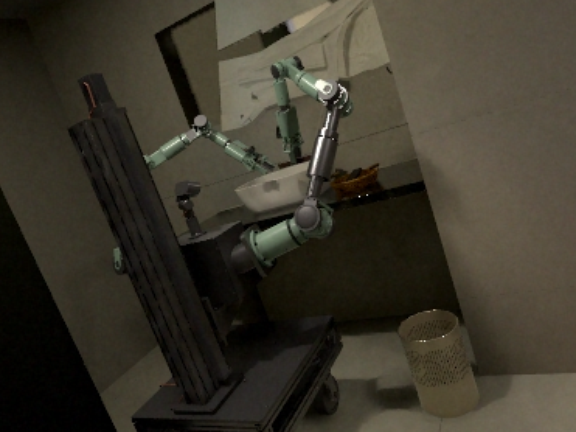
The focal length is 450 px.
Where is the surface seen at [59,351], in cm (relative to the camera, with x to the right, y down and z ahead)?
(-78.8, 47.0, 157.0)

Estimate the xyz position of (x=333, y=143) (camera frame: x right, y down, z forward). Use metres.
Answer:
(0.136, -0.217, 1.369)

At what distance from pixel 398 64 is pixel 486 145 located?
376 millimetres

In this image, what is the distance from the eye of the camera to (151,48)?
2439 millimetres

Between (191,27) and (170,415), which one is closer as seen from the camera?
(170,415)

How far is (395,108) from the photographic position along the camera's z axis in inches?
79.28

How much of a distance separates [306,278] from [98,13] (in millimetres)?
1853

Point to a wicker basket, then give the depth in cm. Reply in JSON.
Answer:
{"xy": [354, 184], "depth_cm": 178.0}

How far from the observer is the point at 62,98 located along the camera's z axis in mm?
2816

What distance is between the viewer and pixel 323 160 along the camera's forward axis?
1.36 meters

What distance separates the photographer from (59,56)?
271.9 cm

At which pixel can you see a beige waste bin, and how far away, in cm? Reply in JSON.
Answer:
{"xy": [444, 384], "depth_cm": 148.8}

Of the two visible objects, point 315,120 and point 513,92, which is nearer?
point 513,92

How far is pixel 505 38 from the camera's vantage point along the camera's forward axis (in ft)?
4.28

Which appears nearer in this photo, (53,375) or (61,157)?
(53,375)

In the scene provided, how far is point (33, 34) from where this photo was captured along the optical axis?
2751mm

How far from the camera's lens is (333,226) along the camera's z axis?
1443 millimetres

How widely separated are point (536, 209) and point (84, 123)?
1352 mm

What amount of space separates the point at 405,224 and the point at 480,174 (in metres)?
0.74
